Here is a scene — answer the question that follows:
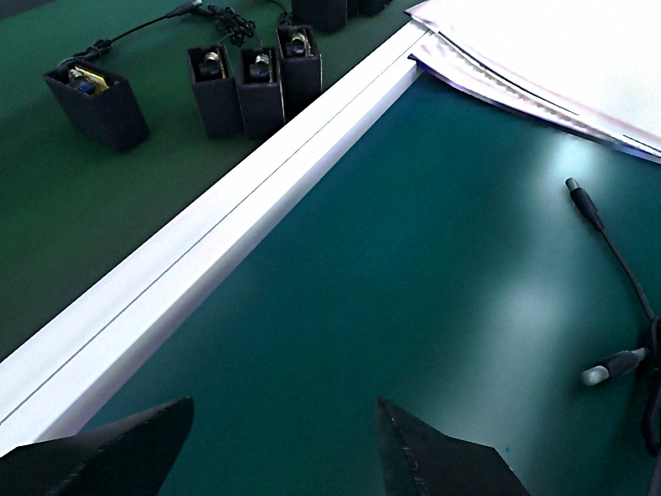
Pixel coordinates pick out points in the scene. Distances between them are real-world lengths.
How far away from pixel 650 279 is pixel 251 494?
0.20m

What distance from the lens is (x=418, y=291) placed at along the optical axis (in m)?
0.18

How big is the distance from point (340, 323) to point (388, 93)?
0.18 meters

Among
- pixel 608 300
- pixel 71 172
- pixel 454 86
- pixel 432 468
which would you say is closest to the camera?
pixel 432 468

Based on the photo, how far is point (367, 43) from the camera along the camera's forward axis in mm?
350

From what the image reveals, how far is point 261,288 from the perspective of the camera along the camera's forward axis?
7.31 inches

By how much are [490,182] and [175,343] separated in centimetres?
19.5

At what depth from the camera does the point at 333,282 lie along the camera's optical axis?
188 mm

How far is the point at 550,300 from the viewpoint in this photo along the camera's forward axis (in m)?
0.18

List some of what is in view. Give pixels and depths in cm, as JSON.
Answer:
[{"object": "plug housing", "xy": [109, 112], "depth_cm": 22.9}, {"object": "white rail", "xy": [34, 401], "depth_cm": 13.7}]

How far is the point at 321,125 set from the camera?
0.793 feet

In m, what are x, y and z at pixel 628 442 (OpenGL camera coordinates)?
(0.111, -0.072, -0.143)

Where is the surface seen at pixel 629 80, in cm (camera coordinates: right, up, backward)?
(22.7, 12.7, -29.1)

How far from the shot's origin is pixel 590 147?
253mm

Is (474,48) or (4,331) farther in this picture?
(474,48)

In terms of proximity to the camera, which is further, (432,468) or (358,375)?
(358,375)

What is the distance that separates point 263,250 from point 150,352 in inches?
2.79

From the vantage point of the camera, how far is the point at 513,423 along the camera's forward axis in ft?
0.48
